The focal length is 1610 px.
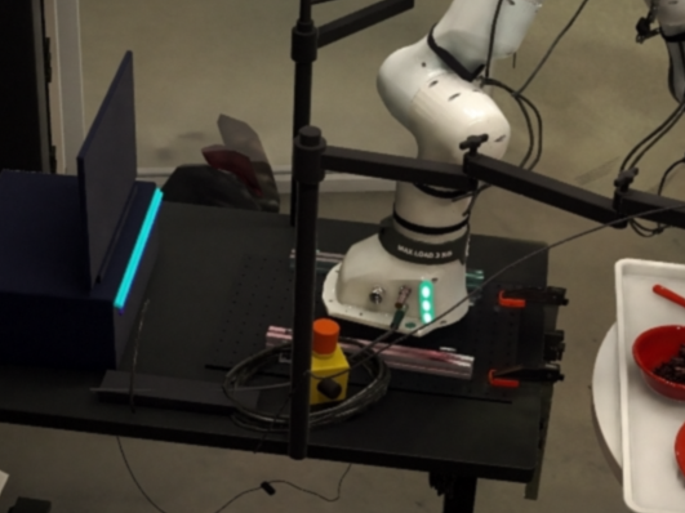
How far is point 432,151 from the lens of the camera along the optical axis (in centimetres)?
221.8

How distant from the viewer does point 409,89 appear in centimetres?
225.0

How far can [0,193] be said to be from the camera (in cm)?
250.7

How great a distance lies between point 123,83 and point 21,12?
1246 millimetres

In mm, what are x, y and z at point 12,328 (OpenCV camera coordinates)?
(-477, 103, 2323)

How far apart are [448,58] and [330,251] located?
527 mm

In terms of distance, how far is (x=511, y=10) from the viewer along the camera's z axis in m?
2.173

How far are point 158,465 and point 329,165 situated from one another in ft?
5.135

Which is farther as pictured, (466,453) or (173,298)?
(173,298)

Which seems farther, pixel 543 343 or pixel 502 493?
pixel 502 493

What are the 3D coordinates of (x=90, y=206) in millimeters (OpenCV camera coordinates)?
(-349, -69, 2230)

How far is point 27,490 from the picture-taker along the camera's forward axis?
3.310m

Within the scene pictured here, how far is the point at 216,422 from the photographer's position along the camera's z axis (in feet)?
7.455

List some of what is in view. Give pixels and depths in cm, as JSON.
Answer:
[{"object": "metal spoon", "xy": [665, 291], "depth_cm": 270.4}, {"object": "dark box", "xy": [40, 285], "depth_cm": 230.2}]

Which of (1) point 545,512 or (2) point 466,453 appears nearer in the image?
(2) point 466,453

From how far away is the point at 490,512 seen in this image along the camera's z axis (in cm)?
331.9

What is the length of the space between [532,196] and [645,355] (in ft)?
2.337

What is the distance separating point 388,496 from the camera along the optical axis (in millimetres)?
3344
